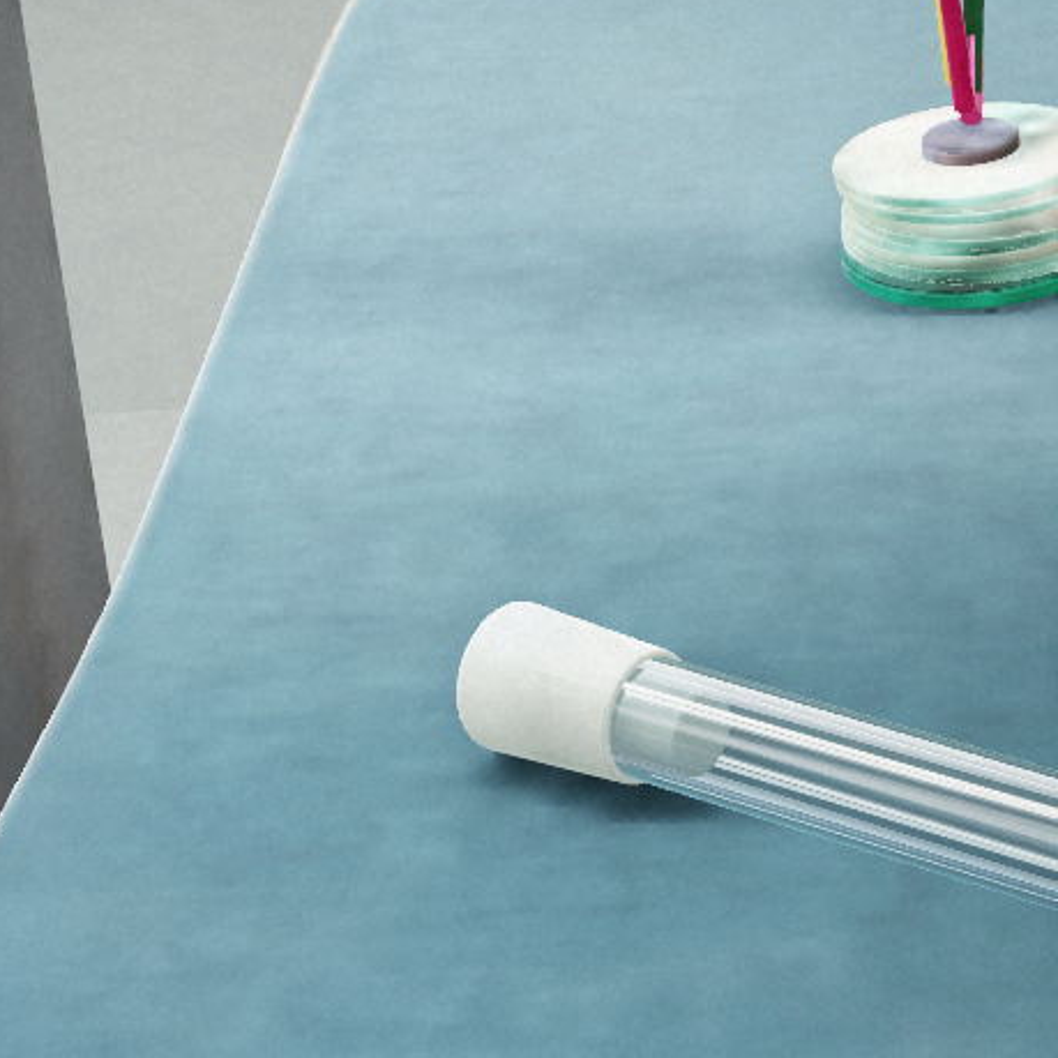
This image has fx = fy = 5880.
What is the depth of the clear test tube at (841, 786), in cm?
67.8
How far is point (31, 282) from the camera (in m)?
1.19
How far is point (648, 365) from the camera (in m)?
0.81
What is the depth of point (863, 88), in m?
0.90
